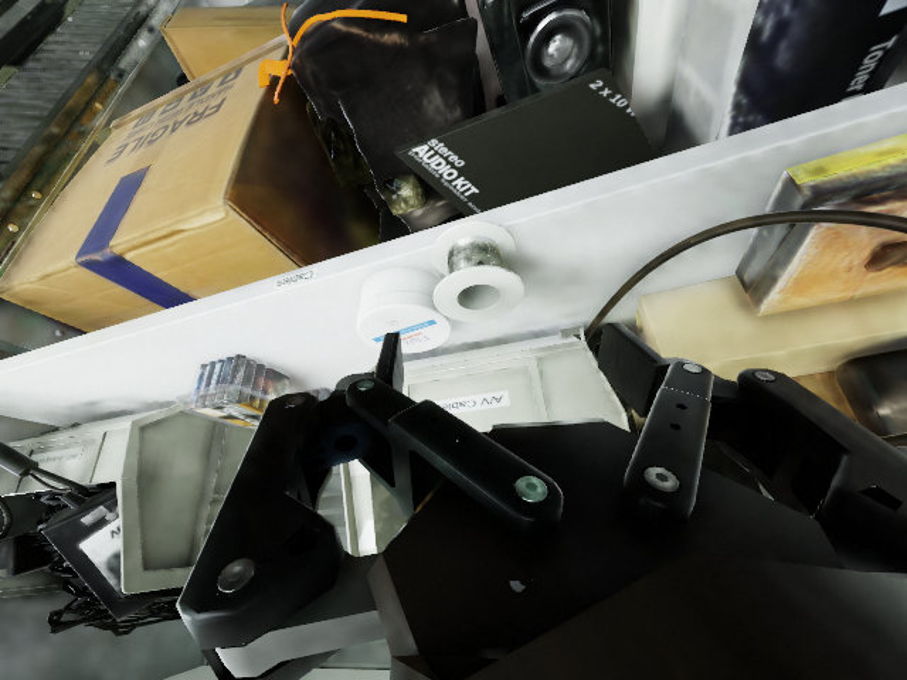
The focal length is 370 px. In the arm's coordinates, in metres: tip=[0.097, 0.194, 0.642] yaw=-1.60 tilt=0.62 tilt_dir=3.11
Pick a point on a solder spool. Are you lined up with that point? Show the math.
Solder spool: pixel (461, 250)
Spot straight below the gripper: above the image
Gap right in the image: about -0.010 m
Gap up in the image: about -0.017 m
Image right, in the arm's axes = (cos(yaw), sin(yaw)) = (cos(-1.60), sin(-1.60)) = (-0.029, -1.000)
Image up, in the arm's axes = (-sin(yaw), cos(yaw)) = (1.000, -0.029)
Move = gap right * image right + gap up * image up = -0.010 * (-0.029, -1.000) + (-0.017) * (1.000, -0.029) = (-0.017, 0.010) m
New position = tip + move = (0.097, 0.194) + (-0.017, 0.010) = (0.080, 0.204) m
Distance to move = sqrt((-0.017)^2 + 0.010^2) = 0.01972 m
Lined up (within 0.02 m)? 0.01972 < 0.02, so yes
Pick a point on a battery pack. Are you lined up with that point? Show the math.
Battery pack: pixel (254, 386)
Spot straight below the gripper: above the image
Gap right in the image: about -0.191 m
Gap up in the image: about -0.169 m
Image right, in the arm's axes = (cos(yaw), sin(yaw)) = (cos(-1.60), sin(-1.60)) = (-0.029, -1.000)
Image up, in the arm's axes = (-sin(yaw), cos(yaw)) = (1.000, -0.029)
Move = gap right * image right + gap up * image up = -0.191 * (-0.029, -1.000) + (-0.169) * (1.000, -0.029) = (-0.163, 0.196) m
New position = tip + move = (0.097, 0.194) + (-0.163, 0.196) = (-0.066, 0.390) m
Distance to move = sqrt((-0.163)^2 + 0.196^2) = 0.255 m
Lined up (within 0.02 m)? 0.255 >= 0.02, so no
